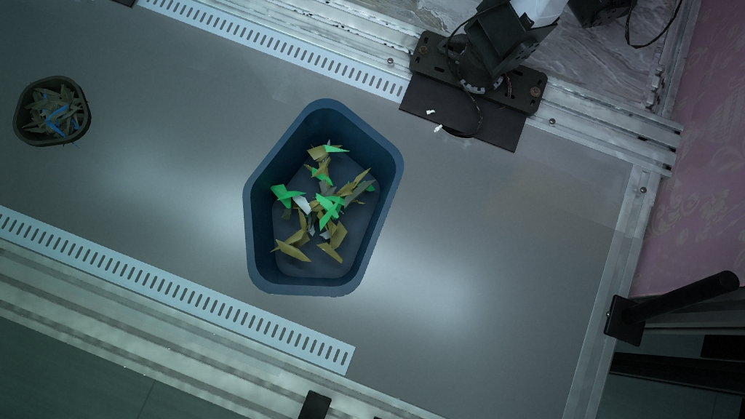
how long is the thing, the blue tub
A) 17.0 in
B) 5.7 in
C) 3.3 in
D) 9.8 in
D
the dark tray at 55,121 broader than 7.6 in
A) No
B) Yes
A
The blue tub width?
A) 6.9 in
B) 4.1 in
A
